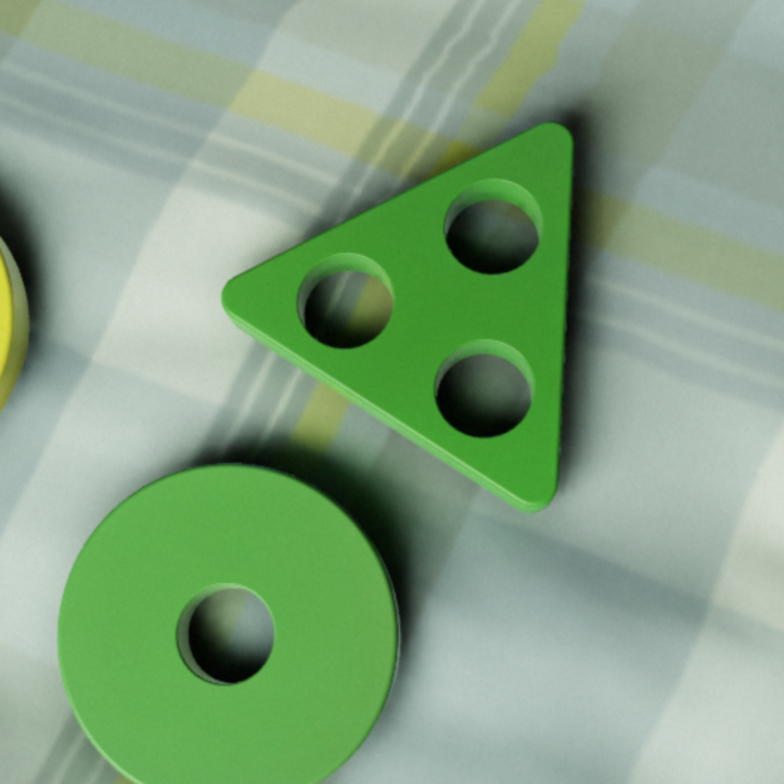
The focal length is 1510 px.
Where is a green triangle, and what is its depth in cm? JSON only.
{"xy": [414, 338], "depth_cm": 19.8}
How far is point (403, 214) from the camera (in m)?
0.201
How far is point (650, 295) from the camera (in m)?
0.205
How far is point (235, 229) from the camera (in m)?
0.210
